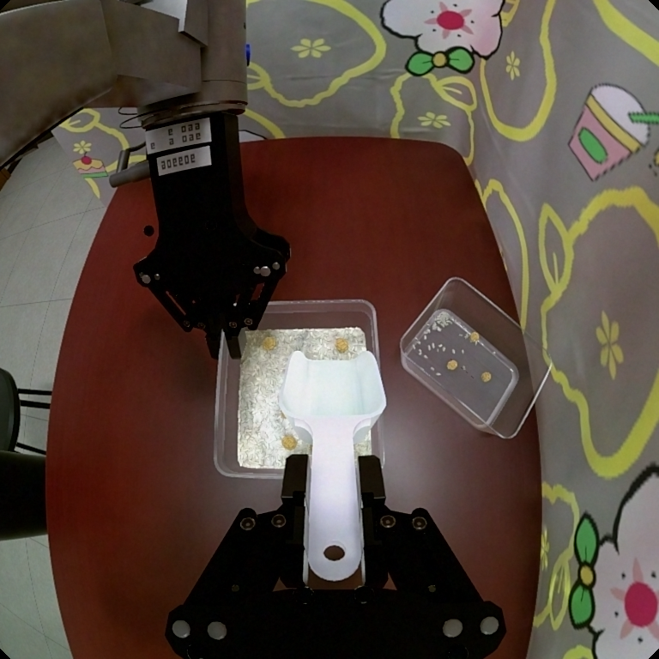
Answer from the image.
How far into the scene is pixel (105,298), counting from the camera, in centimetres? I'd say 34.9 centimetres.
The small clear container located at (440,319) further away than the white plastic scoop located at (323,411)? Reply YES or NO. YES.
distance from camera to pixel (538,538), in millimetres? Maybe 241 millimetres.
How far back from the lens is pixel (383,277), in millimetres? 355 millimetres.
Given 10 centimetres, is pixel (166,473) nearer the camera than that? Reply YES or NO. NO.
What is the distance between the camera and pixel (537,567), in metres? Around 0.227 metres.
